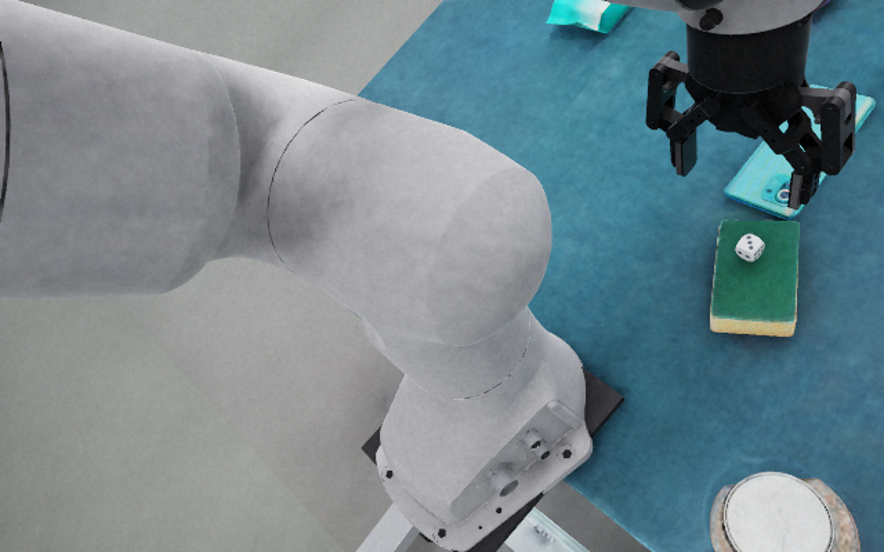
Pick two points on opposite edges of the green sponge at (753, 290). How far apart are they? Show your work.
Real size ~ 10.7 cm
Endpoints: (752, 333), (756, 221)
Size in pixels = sqrt((756 - 752)**2 + (333 - 221)**2) = 112 px
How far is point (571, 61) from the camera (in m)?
0.86
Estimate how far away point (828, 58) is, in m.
0.71
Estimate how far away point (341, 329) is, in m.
1.71
